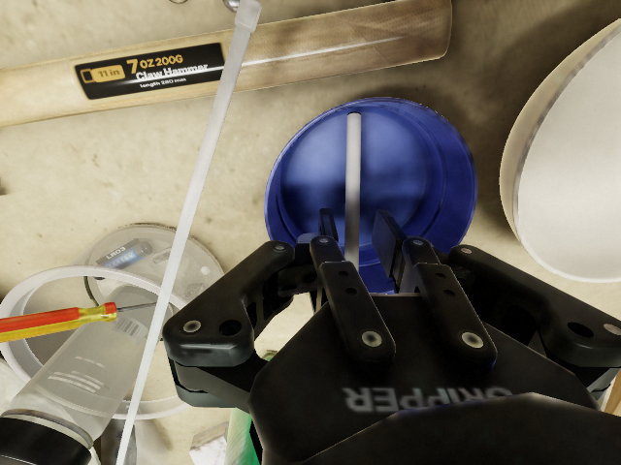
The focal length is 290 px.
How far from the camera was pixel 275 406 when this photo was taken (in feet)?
0.207

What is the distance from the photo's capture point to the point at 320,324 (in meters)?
0.085

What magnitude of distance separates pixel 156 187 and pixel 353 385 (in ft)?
0.574

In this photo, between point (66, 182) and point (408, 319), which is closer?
point (408, 319)

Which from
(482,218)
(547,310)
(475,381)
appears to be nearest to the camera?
(475,381)

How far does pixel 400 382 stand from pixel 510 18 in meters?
0.191

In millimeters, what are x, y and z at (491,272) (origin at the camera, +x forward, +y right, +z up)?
(110, 67, -15)

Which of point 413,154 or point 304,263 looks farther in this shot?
point 413,154

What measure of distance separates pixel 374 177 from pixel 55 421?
0.681ft

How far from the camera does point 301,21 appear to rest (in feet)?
0.451

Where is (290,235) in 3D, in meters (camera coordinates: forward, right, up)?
(0.183, -0.012, -0.002)

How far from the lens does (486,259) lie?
0.116 meters

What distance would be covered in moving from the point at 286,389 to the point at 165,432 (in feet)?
1.074

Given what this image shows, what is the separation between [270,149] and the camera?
0.181 m

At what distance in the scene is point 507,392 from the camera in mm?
68

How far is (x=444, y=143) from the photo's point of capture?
0.153 meters

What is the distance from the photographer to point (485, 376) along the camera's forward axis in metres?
0.071
